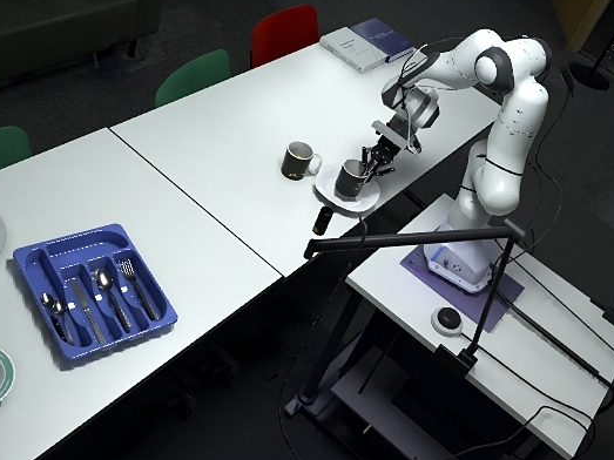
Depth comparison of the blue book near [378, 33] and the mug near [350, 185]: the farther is the blue book.
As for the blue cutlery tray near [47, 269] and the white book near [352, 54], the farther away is the white book.
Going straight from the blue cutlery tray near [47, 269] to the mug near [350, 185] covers 3.1 ft.
